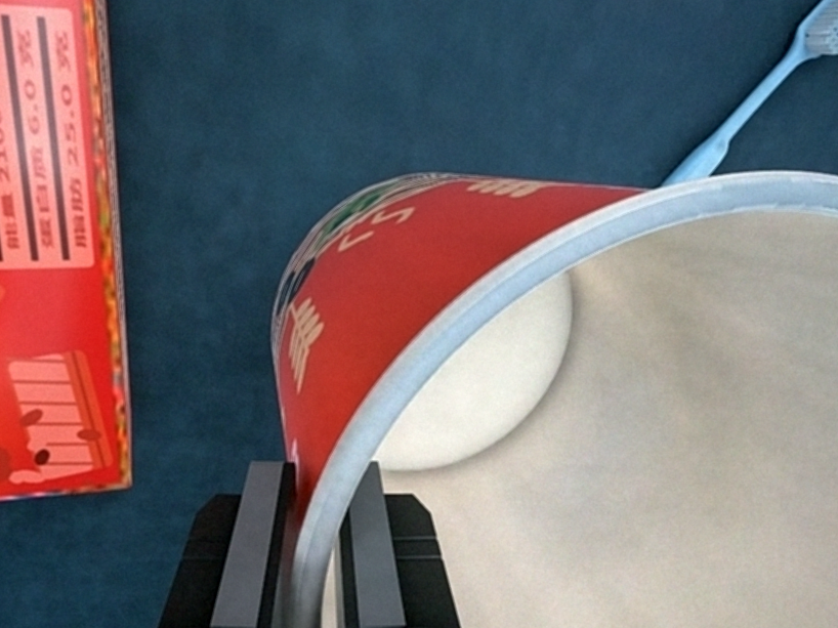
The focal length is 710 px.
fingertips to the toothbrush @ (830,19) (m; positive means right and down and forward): (0.185, -0.079, 0.200)
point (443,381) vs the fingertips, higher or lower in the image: higher
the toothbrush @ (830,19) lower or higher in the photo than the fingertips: higher
